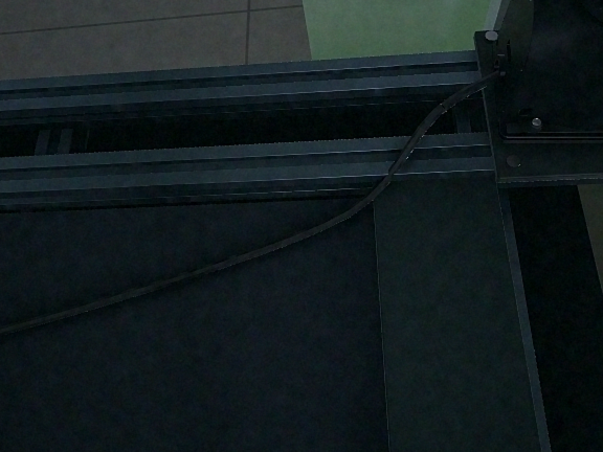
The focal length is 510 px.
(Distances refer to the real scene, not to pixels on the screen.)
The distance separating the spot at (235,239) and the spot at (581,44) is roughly 24 centimetres.
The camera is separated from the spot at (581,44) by 26 centimetres.
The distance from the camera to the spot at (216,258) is 36 centimetres.
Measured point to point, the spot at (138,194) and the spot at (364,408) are 22 centimetres apart.
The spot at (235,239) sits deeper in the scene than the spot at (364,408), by 5 centimetres.
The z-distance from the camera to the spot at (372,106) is 39 centimetres.
